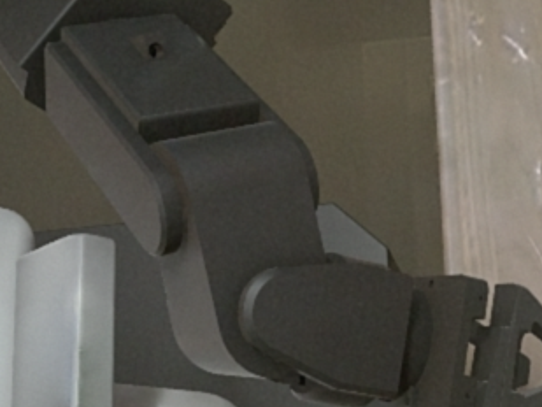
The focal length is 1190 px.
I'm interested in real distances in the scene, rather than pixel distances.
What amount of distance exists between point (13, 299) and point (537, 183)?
1.145 feet

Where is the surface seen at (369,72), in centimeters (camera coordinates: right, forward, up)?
(14.2, 172.2, 18.9)

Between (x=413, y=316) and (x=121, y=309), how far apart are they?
897mm

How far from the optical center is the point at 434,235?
1623mm

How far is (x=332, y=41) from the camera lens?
1.75 m

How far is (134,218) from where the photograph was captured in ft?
1.80

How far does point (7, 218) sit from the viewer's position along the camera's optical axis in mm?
823

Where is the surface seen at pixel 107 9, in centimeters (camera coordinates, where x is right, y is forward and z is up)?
(-8.3, 62.8, 10.0)

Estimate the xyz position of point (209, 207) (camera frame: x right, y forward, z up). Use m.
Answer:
(-0.026, 0.518, -0.002)

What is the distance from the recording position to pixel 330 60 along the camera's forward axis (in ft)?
5.72

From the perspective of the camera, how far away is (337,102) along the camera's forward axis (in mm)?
1719

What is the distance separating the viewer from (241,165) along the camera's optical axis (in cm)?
52.8

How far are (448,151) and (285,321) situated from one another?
254 millimetres

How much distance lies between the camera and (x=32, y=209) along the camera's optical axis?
5.838ft

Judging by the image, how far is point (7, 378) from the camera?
0.79 m

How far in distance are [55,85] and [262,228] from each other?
15.1 cm
